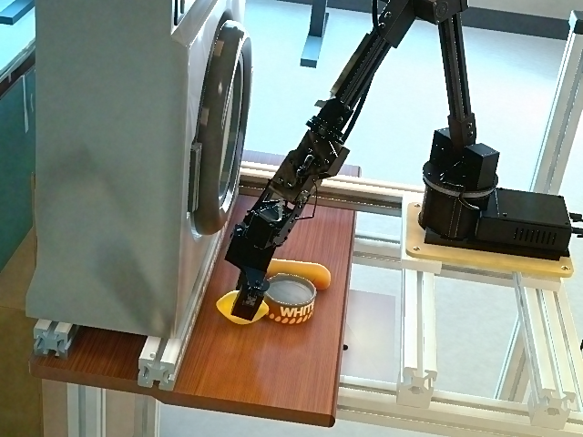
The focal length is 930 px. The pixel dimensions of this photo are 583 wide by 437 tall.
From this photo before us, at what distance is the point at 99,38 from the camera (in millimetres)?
869

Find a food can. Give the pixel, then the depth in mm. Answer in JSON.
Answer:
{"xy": [286, 312], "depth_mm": 1140}

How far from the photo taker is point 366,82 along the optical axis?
103.7cm

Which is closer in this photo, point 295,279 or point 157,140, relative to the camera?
point 157,140

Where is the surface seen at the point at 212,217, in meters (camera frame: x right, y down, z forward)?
(-0.088, -0.002, 1.043)

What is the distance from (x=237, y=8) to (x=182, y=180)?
31.5 centimetres

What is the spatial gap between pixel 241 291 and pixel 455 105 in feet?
1.168

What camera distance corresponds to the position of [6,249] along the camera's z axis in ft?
4.315

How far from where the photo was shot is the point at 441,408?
107.9 centimetres

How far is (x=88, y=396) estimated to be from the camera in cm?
112.5

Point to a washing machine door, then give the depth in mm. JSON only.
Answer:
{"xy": [220, 147], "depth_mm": 993}

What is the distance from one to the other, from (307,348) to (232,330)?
0.094m

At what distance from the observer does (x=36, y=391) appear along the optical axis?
1.252 m

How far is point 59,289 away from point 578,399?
63.0 centimetres

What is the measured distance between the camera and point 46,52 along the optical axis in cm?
88.2

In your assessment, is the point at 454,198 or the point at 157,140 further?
the point at 454,198

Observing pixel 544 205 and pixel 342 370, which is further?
pixel 544 205

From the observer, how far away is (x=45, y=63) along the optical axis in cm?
88.7

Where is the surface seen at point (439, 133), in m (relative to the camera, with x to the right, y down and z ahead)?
(0.193, -0.111, 1.219)
